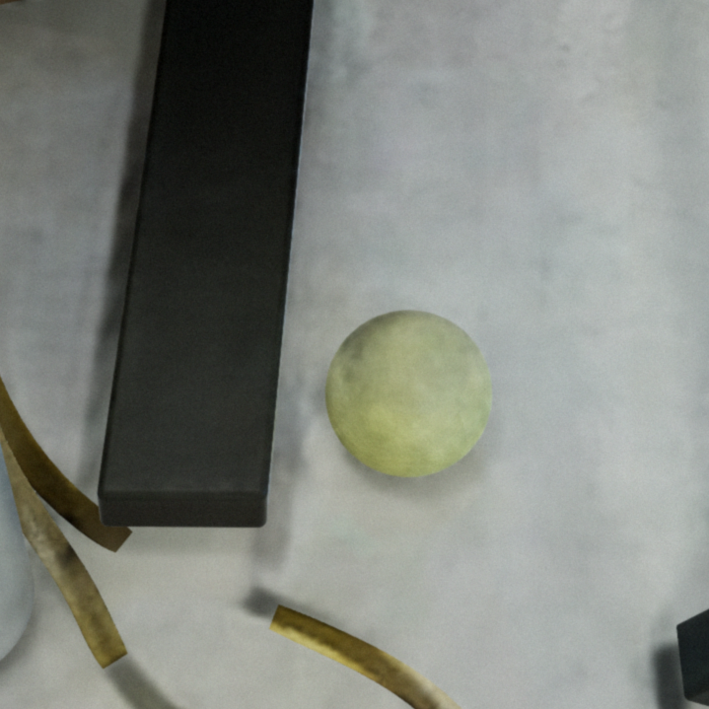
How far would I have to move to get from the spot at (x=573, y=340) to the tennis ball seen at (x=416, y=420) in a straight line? 4.4 inches
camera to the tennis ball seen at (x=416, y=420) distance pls 31.7 inches
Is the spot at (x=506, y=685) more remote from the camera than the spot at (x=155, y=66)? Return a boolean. false
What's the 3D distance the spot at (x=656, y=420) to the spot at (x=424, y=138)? 6.6 inches
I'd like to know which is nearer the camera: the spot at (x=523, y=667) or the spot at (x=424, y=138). the spot at (x=523, y=667)
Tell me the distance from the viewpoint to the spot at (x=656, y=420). 34.2 inches
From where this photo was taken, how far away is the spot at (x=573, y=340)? 35.0 inches
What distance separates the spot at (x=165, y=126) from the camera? 34.6 inches
